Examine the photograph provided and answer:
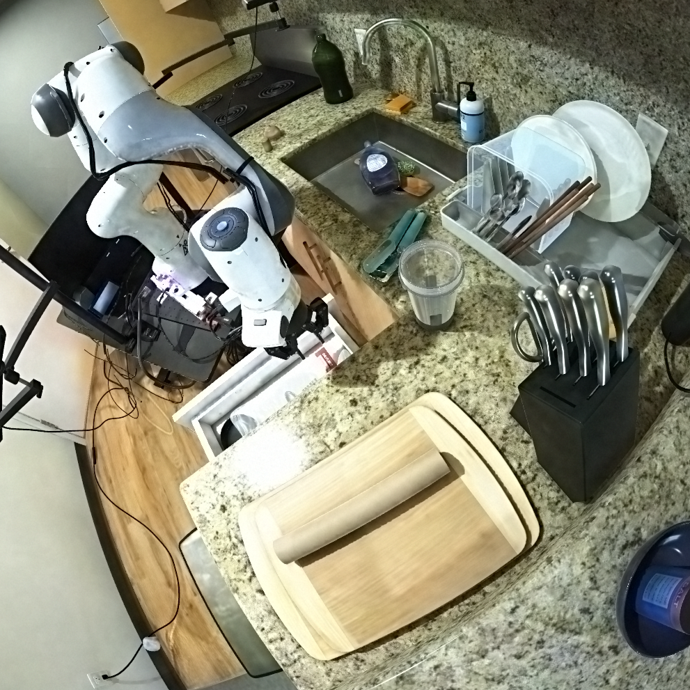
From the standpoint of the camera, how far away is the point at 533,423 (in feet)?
1.407

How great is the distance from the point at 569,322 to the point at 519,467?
0.285 m

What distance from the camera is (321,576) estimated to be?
47.5cm

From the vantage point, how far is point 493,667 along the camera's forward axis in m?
0.294

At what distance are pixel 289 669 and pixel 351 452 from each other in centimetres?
41.4

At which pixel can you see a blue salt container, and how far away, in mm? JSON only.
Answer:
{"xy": [670, 588], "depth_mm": 209}

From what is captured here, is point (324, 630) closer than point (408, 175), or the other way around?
point (324, 630)

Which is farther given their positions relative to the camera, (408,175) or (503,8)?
(408,175)

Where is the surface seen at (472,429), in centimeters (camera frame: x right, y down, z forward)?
(20.2, 13.5, 53.7)

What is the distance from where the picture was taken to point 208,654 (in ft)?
3.725

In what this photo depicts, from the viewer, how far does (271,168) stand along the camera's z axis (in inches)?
40.29

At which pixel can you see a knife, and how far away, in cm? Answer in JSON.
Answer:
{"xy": [592, 299], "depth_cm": 27.5}

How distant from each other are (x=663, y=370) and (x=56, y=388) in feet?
8.768

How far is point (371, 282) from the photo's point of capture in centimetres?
73.5

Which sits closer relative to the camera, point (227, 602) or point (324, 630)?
point (324, 630)

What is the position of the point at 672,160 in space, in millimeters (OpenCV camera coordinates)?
(662, -374, 442)

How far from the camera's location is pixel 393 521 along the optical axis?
1.607ft

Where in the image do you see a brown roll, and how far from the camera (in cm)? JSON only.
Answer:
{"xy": [376, 503], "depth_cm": 46.9}

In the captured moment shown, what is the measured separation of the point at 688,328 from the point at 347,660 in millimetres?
816

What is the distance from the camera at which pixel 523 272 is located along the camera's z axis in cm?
55.1
